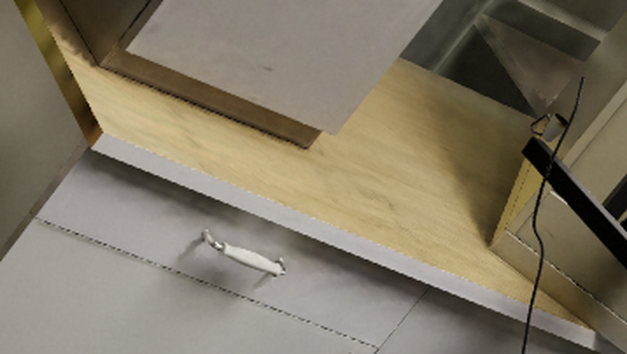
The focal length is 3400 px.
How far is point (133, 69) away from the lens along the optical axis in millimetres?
4416

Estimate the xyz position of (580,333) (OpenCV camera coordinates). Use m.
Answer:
(0.376, 0.220, 4.770)

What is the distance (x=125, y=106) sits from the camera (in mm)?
4341

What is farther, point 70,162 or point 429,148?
point 429,148

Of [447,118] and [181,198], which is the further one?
[447,118]

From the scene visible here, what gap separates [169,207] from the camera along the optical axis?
4.371 meters

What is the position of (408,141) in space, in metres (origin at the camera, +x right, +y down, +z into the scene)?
(0.138, -0.052, 4.927)

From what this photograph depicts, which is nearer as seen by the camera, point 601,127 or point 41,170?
point 41,170

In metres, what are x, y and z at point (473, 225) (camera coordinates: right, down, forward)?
(0.227, 0.068, 4.814)

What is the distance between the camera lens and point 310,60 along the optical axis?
4.494m

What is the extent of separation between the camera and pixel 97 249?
4.374 metres

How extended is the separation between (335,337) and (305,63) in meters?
0.394

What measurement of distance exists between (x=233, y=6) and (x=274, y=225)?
0.298m

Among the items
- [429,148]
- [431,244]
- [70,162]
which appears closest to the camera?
[70,162]

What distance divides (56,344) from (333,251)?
38.9 centimetres

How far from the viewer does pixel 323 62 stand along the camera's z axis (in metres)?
4.505

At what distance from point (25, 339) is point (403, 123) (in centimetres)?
80.2

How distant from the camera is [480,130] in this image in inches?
203.78

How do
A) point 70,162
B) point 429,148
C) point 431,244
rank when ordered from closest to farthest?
1. point 70,162
2. point 431,244
3. point 429,148

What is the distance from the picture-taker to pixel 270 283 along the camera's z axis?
14.827ft

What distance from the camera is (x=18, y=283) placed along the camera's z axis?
14.305 ft

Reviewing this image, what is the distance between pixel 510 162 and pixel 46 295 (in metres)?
1.007

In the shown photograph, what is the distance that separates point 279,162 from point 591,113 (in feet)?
1.684
